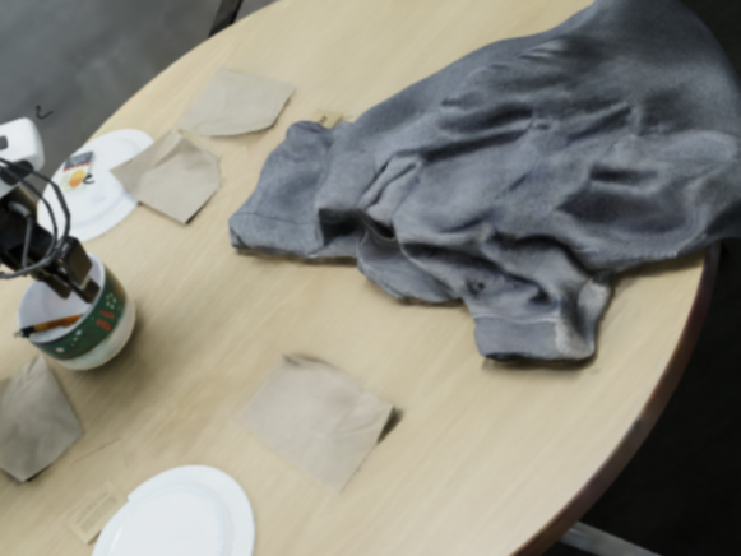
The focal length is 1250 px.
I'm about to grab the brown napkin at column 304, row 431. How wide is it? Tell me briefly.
Around 0.10 metres across.
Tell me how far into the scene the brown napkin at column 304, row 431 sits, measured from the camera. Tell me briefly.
Maybe 1.21 metres.
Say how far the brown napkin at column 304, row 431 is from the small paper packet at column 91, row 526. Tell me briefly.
Estimated: 0.25 metres.
